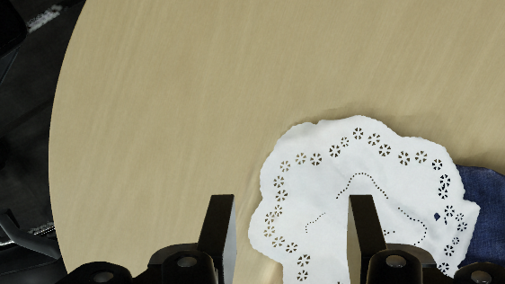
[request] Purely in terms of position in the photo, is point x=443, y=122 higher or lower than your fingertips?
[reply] Higher.
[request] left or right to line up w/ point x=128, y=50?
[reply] Left.
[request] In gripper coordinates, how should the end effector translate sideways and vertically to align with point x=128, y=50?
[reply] Left 0.150 m, down 0.035 m.
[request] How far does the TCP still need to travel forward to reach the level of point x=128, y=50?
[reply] Approx. 0.411 m.
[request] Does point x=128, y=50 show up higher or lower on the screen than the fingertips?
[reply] Higher.
